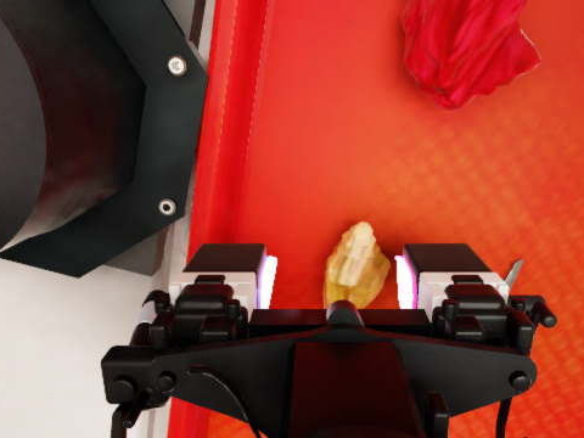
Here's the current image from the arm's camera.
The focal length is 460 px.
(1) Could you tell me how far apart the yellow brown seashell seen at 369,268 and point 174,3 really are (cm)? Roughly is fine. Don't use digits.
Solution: fourteen centimetres
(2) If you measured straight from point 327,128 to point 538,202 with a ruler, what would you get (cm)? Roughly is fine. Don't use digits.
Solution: eleven centimetres
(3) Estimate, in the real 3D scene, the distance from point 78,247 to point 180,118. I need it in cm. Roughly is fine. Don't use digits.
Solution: eight centimetres
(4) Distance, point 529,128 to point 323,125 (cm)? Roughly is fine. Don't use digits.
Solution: nine centimetres
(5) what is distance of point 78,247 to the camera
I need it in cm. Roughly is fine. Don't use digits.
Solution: twenty-three centimetres
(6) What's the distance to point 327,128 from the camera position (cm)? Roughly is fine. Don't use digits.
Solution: twenty-two centimetres
